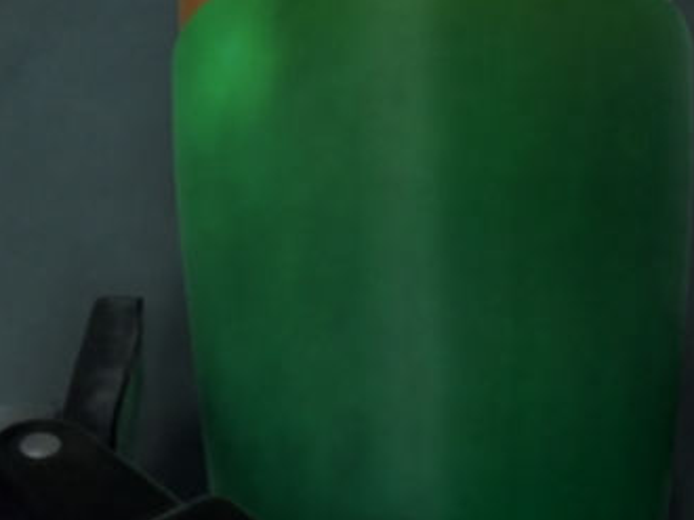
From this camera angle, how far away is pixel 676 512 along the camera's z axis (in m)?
0.180

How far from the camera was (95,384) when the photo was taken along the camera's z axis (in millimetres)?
129

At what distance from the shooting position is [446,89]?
128mm

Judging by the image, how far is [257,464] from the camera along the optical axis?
13.1 cm

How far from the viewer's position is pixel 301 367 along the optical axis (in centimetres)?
12.8

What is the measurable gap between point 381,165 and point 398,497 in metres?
0.036

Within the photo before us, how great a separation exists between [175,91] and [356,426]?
59 millimetres

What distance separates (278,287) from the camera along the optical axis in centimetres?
13.1

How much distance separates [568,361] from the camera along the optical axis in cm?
12.7

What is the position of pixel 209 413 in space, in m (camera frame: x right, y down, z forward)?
(-0.018, 0.019, 0.142)

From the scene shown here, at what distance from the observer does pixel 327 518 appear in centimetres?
12.5

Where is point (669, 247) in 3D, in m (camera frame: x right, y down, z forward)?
(0.039, -0.002, 0.140)

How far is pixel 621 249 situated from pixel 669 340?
0.048 feet

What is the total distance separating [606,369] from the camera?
0.129m

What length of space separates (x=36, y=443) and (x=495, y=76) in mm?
65

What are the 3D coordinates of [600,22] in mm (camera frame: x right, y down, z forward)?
(31, -29, 136)
